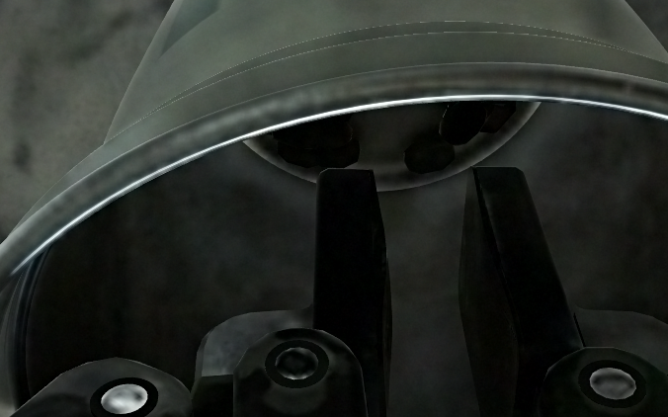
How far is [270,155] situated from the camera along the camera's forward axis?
21.9cm

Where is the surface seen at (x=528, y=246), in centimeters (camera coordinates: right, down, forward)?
(2.1, 0.4, 12.0)

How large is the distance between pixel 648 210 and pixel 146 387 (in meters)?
0.095

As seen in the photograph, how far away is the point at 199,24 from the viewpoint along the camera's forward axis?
12.4cm

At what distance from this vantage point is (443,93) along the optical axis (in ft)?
0.250

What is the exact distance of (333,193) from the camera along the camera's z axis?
0.425 feet

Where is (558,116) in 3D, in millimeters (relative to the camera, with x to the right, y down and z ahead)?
(42, -17, 203)

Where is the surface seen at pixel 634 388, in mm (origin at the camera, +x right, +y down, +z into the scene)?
(27, 16, 97)

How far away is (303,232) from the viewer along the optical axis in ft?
0.677

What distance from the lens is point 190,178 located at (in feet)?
0.620

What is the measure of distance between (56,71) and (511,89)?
0.496ft

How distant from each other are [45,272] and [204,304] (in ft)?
0.203

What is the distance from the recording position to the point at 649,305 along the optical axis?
15.7 cm

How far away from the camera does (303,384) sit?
0.315ft

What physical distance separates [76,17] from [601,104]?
0.147 meters

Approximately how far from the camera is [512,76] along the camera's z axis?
0.249ft
